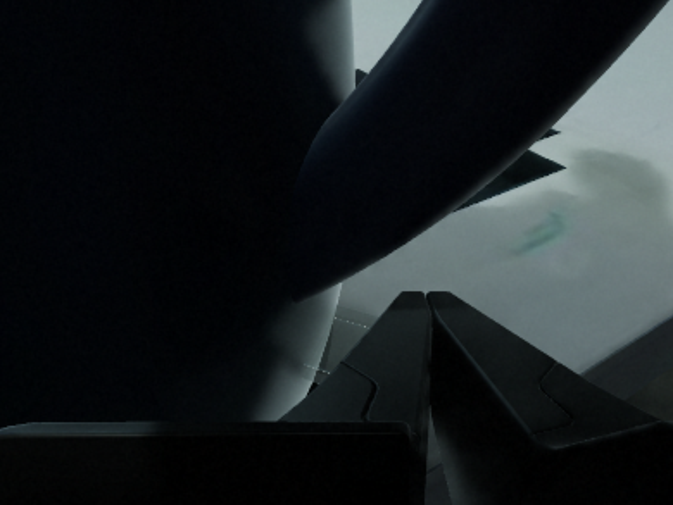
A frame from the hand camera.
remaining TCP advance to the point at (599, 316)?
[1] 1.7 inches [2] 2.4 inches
2
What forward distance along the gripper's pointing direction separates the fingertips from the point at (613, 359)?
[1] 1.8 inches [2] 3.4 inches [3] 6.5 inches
1
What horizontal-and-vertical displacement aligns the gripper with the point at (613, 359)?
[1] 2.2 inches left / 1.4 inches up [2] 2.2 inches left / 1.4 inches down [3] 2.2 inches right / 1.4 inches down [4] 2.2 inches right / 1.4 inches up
3
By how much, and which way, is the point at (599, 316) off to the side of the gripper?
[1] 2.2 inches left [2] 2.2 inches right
2
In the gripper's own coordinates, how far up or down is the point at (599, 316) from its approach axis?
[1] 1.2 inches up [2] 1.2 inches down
2
